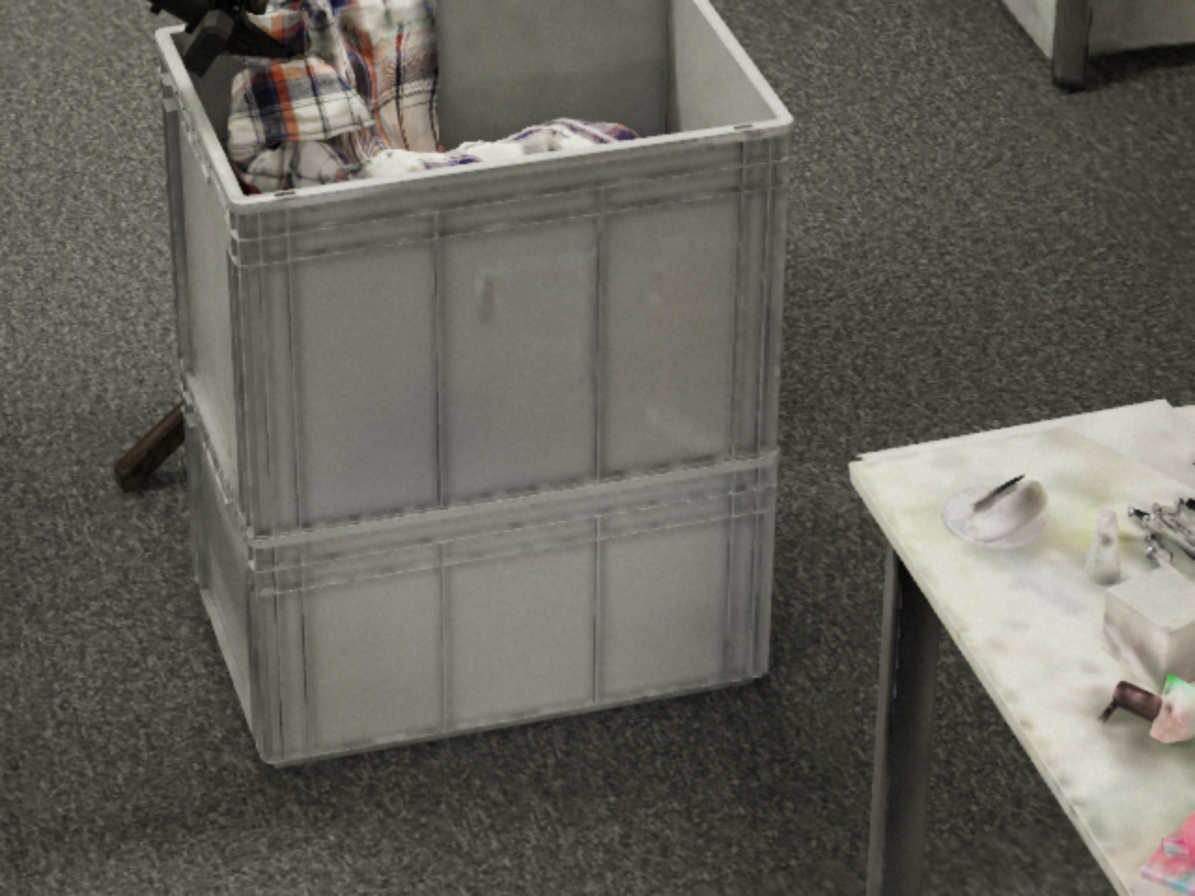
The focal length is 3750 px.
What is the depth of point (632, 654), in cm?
422.1
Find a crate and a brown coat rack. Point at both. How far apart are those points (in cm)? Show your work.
Crate: pixel (633, 631), depth ~ 420.4 cm
Brown coat rack: pixel (139, 463), depth ~ 459.2 cm
Offset in the image plane ~ 63.1 cm
Depth offset = 459.2 - 420.4 = 38.8 cm
Distance = sqrt(offset in the image plane**2 + depth offset**2) = sqrt(63.1**2 + 38.8**2) = 74.1 cm
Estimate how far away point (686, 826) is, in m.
4.09
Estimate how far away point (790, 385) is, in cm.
482.5
